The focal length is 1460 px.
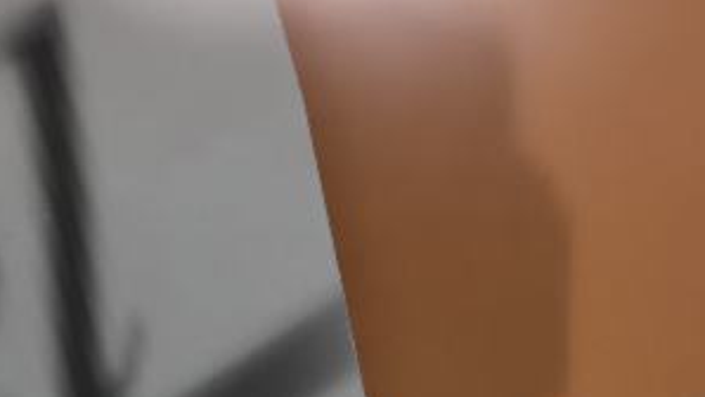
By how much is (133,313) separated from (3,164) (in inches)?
0.64

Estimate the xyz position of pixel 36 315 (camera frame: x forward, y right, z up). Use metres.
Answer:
(0.108, -0.023, -0.009)

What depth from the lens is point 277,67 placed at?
0.393ft

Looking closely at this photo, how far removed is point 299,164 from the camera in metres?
0.123

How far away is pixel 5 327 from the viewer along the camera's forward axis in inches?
4.20

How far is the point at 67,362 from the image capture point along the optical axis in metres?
0.111

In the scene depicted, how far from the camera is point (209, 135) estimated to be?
11.6 cm

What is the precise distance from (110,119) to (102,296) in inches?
0.53

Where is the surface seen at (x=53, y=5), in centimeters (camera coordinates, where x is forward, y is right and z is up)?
(10.7, -2.1, 1.4)

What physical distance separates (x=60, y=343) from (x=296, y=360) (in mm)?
24

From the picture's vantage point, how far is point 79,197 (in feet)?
0.357

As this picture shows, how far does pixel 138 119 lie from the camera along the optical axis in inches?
4.40

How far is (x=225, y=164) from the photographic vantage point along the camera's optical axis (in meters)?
0.118

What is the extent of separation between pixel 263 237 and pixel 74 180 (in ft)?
0.062

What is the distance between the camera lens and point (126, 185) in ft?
0.366

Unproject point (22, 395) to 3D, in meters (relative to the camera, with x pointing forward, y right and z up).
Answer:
(0.109, -0.024, -0.014)
